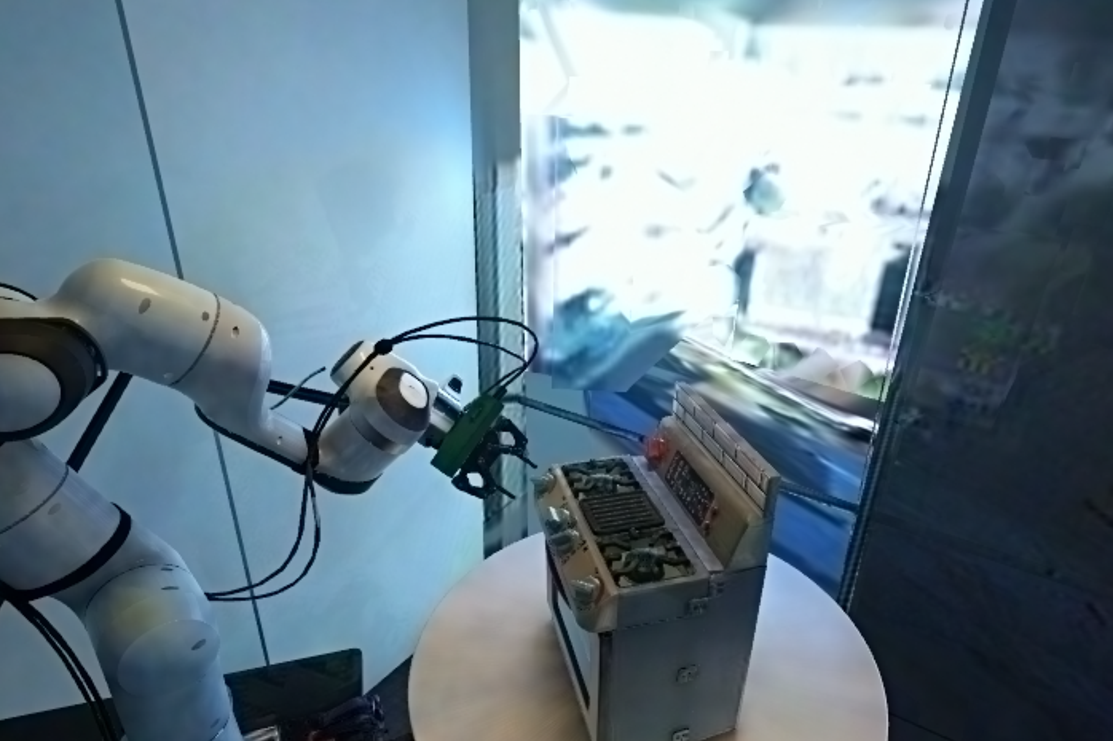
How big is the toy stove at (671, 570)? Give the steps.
True size: about 50.1 cm
Endpoints: (643, 455), (712, 735)
Size in pixels = sqrt((712 - 643)^2 + (735 - 455)^2) = 288 px
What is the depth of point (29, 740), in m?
1.035
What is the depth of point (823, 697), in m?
1.248
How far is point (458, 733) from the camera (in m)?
1.123
